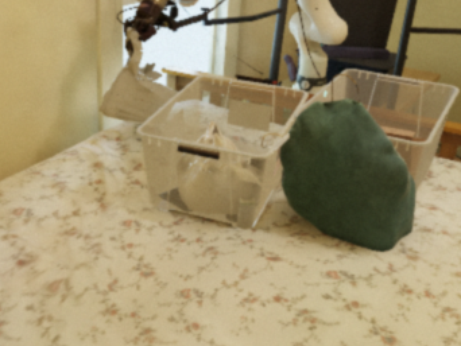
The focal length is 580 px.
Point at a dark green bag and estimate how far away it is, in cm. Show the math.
Position in the image: (359, 202)
Edges: (296, 119), (397, 242)
Apparent span = √((397 - 296)² + (242 - 119)²) = 159 px
True span ≈ 40.7 cm
Depth = focal length × true span / apparent span = 580 × 40.7 / 159 = 148.5 cm
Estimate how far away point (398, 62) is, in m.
2.367
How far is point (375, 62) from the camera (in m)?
2.580
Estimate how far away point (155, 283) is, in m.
1.373
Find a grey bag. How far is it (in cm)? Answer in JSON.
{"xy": [120, 100], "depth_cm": 194.3}
